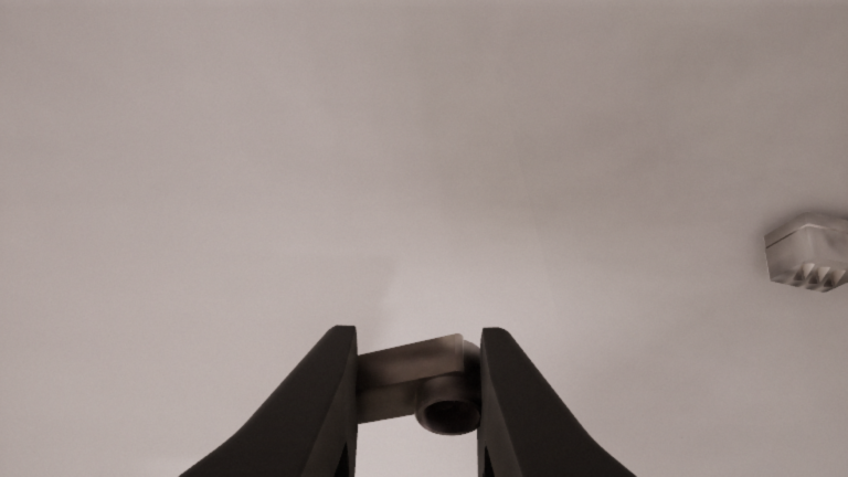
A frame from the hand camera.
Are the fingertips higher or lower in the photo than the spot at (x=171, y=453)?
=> Higher
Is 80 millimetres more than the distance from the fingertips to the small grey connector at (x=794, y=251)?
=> Yep
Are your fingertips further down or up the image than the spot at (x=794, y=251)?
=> Down
